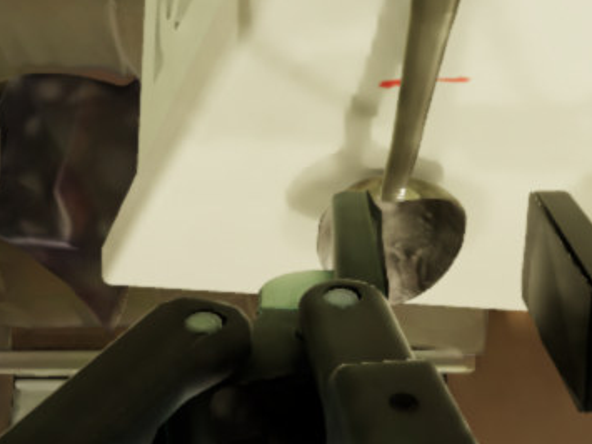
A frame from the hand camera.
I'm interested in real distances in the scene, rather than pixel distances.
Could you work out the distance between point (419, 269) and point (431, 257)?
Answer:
7 mm
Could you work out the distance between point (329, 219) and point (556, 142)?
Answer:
65 mm
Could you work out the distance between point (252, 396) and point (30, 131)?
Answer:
1741 mm
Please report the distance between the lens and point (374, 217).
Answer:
156 mm
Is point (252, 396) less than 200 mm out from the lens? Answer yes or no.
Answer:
yes
